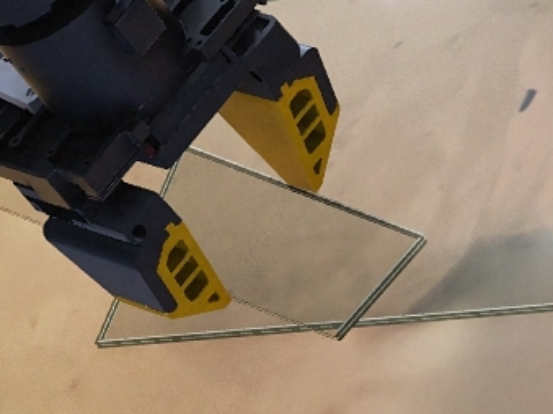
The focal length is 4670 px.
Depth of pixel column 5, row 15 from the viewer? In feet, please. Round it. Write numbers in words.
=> Five feet.
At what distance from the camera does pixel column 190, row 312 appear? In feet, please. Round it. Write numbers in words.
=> Six feet.
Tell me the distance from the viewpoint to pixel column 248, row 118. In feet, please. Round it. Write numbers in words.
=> Six feet.
